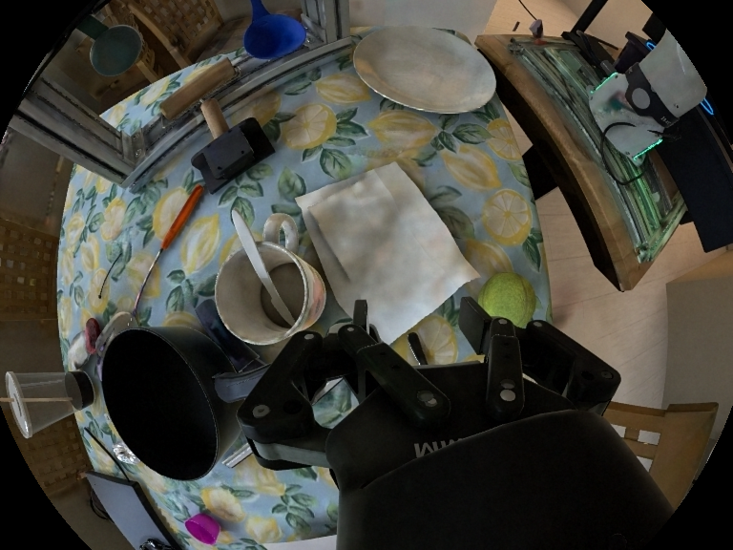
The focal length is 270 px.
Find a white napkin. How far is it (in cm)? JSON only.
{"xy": [360, 243], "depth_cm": 29.1}
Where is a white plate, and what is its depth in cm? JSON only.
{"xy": [412, 74], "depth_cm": 32.1}
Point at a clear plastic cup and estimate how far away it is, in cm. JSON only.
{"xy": [84, 381], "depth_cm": 25.8}
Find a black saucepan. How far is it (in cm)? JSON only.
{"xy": [178, 437], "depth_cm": 26.6}
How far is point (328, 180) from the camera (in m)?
0.31
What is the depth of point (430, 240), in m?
0.28
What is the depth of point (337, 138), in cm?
31.7
